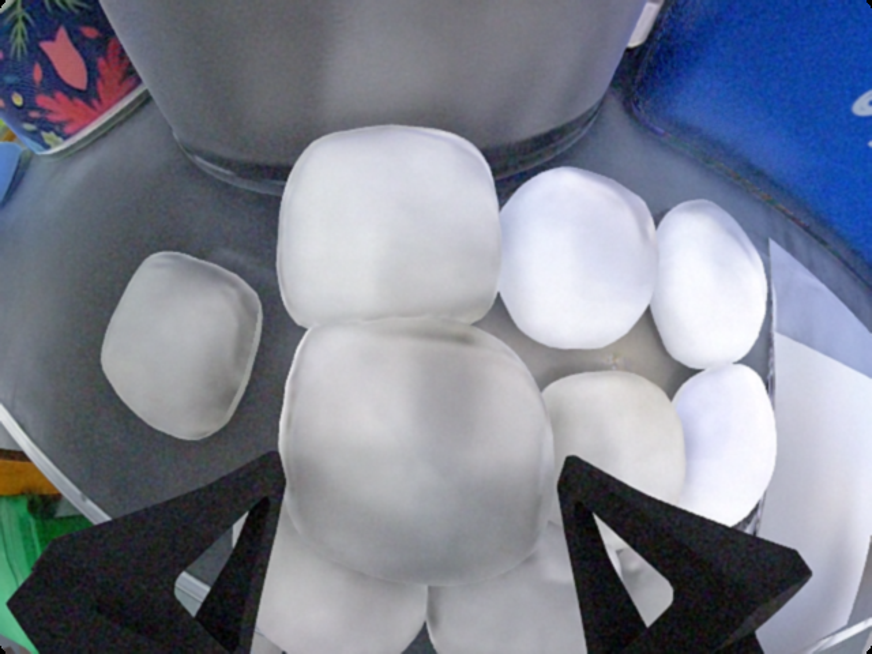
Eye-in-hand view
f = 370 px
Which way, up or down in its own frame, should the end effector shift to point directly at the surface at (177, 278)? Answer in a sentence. For pointing at the surface at (177, 278), the required vertical shift in the gripper's own frame is up.
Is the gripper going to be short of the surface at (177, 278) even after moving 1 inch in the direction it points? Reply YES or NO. YES
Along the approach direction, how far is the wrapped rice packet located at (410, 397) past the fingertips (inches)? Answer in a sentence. The remaining forward travel before the fingers are even with the wrapped rice packet located at (410, 397) is 0.5 inches.
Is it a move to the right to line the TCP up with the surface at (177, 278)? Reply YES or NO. NO
